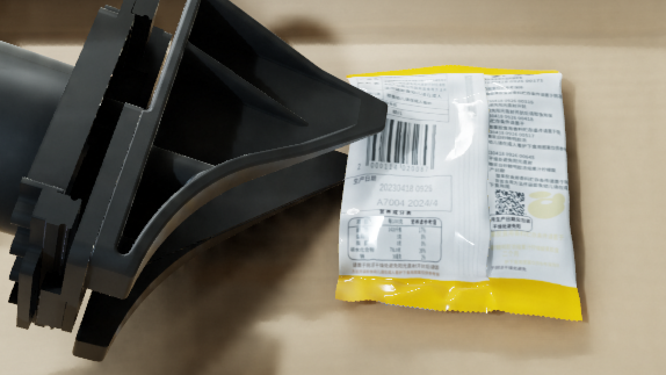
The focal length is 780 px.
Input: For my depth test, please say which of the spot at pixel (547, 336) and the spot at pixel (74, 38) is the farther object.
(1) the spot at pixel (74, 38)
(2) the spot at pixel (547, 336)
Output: (1) the spot at pixel (74, 38)
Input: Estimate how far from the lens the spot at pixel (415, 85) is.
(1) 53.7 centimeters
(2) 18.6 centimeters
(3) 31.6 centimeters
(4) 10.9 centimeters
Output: (3) 31.6 centimeters
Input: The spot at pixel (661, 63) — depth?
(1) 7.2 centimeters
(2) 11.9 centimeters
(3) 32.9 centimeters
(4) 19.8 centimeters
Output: (3) 32.9 centimeters
